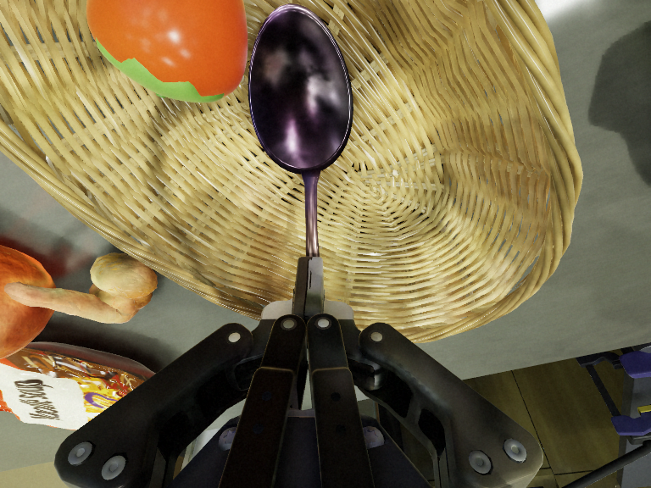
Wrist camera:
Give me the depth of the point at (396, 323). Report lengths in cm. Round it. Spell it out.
twenty centimetres
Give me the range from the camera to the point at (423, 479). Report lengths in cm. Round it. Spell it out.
nine centimetres
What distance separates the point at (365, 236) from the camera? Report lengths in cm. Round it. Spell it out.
twenty-one centimetres
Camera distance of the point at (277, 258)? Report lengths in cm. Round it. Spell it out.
nineteen centimetres
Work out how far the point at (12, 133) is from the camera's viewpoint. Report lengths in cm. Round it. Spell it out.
eleven centimetres
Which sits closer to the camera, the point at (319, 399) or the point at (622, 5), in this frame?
the point at (319, 399)
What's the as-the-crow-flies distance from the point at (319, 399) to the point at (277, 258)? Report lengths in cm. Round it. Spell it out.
ten centimetres
